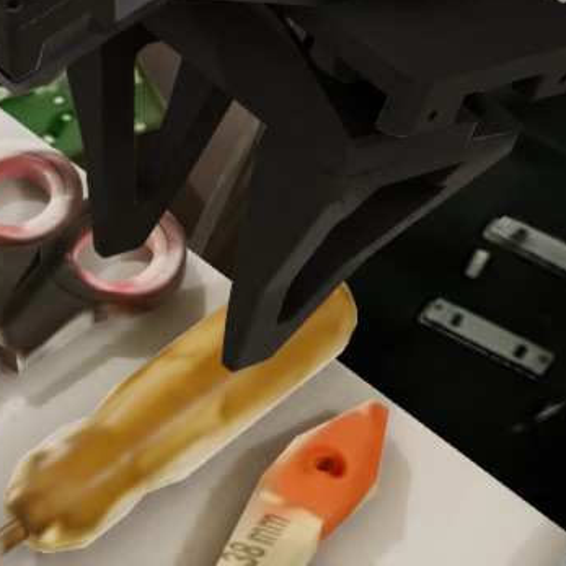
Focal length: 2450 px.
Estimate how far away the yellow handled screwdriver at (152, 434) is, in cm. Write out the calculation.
Actual size ≈ 2.8 cm
Opposite edges: (115, 386), (185, 476)
Apparent size = √((185 - 115)² + (476 - 386)²) = 114 px
Distance from the camera = focal length · actual size / apparent size = 2450 · 2.8 / 114 = 60.2 cm
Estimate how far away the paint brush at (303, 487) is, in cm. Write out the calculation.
Actual size ≈ 2.2 cm
Opposite edges: (275, 461), (341, 523)
Apparent size = √((341 - 275)² + (523 - 461)²) = 91 px
Distance from the camera = focal length · actual size / apparent size = 2450 · 2.2 / 91 = 59.2 cm
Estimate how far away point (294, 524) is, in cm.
58.1
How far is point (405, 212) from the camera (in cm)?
52.8
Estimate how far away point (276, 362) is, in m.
0.596
